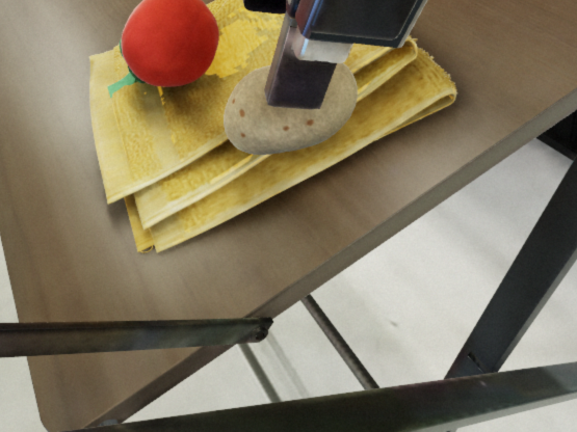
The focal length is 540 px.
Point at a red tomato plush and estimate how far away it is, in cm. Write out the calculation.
Pixel: (173, 24)
Endpoints: (119, 46), (218, 29)
Size in pixels = sqrt((218 - 119)^2 + (46 - 29)^2) = 100 px
Actual size ≈ 5.3 cm
Depth = focal length * actual size / size in pixels = 540 * 5.3 / 100 = 28.6 cm
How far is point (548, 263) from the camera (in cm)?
37.7
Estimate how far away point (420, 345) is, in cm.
87.9
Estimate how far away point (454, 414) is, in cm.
36.0
